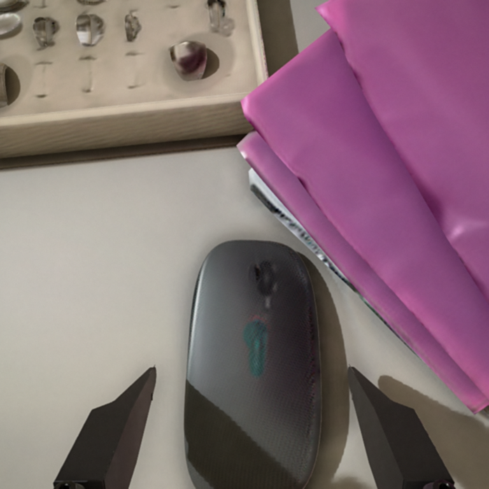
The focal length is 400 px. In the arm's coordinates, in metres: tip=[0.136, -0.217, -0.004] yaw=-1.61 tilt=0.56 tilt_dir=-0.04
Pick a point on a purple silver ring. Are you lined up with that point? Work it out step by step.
Purple silver ring: pixel (183, 53)
Going straight down, the gripper lands at: (249, 364)
Offset right in the image: about -0.030 m
Offset up in the image: about 0.138 m
Image right, in the arm's axes = (cos(yaw), sin(yaw)) = (cos(-1.61), sin(-1.61)) = (-0.039, -0.999)
Image up, in the arm's axes = (-sin(yaw), cos(yaw)) = (0.999, -0.039)
Move = offset right * image right + offset up * image up = -0.030 * (-0.039, -0.999) + 0.138 * (0.999, -0.039) = (0.139, 0.025) m
Goal = tip + move = (0.136, -0.217) + (0.139, 0.025) = (0.275, -0.192) m
Length of the move = sqrt(0.139^2 + 0.025^2) = 0.141 m
Lined up (within 0.02 m)? 0.141 >= 0.02, so no
